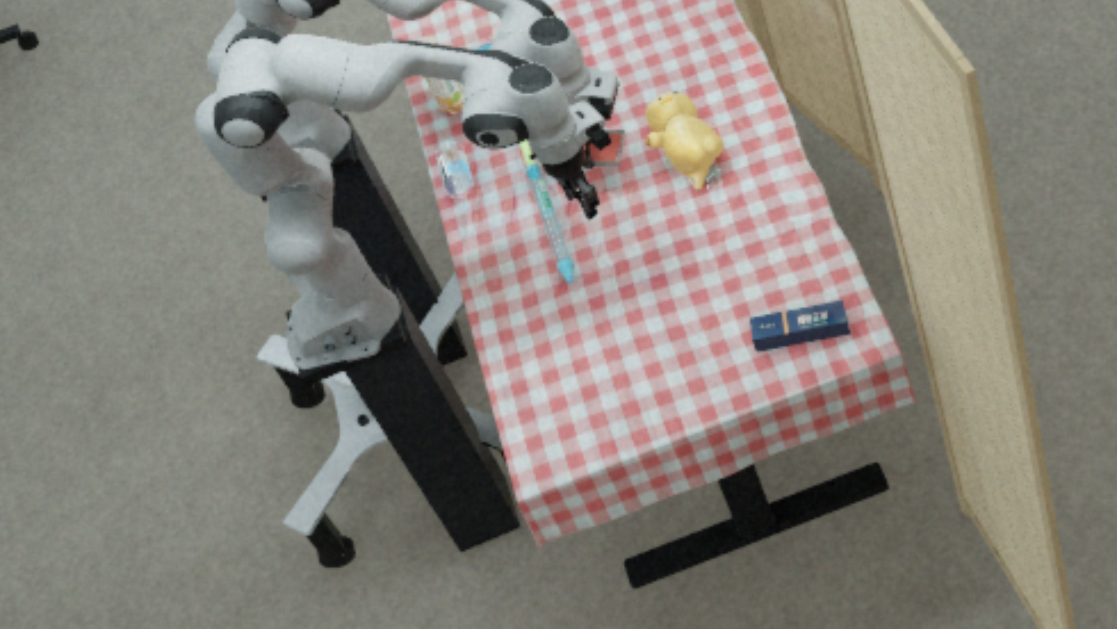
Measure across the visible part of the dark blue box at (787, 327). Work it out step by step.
Physical size ~ 17.2 cm
Edges: (752, 335), (847, 316)
Size in the image = sqrt((847 - 752)**2 + (335 - 316)**2) = 97 px
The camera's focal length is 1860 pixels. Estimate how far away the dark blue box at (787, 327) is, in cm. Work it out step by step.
Depth = focal length * physical size / size in the image = 1860 * 17.2 / 97 = 329.8 cm
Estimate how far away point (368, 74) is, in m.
2.999
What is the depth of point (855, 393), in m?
3.298
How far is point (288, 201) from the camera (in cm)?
324.1
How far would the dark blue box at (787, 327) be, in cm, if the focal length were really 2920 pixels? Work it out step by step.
Depth = focal length * physical size / size in the image = 2920 * 17.2 / 97 = 517.8 cm
